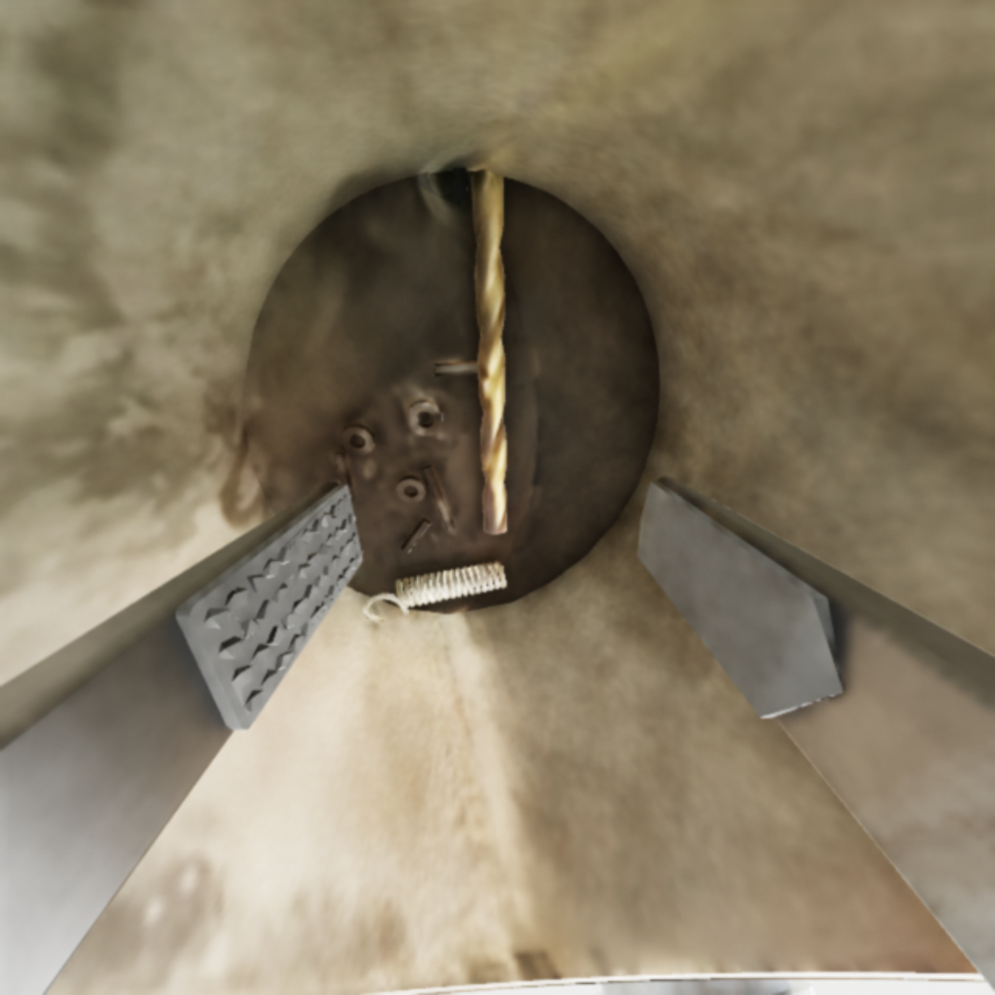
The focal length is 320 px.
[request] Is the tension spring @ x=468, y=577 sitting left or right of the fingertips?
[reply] left
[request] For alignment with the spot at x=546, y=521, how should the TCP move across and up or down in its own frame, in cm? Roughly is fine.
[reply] right: 2 cm, down: 3 cm
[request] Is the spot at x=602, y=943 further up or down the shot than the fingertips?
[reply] down
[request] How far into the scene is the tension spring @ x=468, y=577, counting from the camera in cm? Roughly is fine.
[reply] 14 cm
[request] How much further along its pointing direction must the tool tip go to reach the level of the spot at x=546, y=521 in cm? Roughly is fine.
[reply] 6 cm
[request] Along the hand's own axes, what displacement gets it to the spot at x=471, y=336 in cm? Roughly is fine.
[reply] left: 1 cm, up: 5 cm, forward: 5 cm
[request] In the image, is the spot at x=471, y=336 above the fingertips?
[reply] yes
